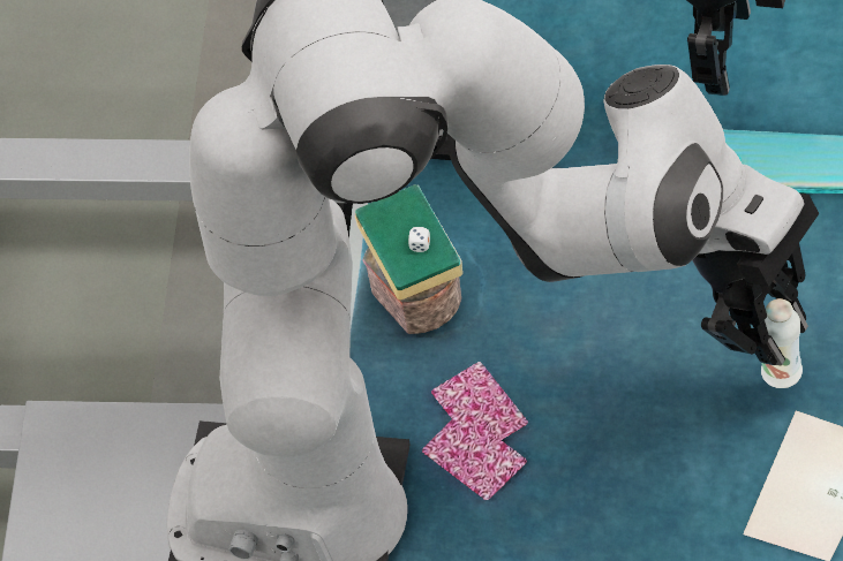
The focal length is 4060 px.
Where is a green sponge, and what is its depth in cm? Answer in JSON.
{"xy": [429, 271], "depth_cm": 381.6}
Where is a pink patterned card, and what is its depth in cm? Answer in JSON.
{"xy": [481, 386], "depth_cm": 386.7}
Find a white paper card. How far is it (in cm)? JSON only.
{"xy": [835, 478], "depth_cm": 379.0}
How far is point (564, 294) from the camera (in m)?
3.920
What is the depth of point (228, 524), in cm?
372.7
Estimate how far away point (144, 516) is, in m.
4.448
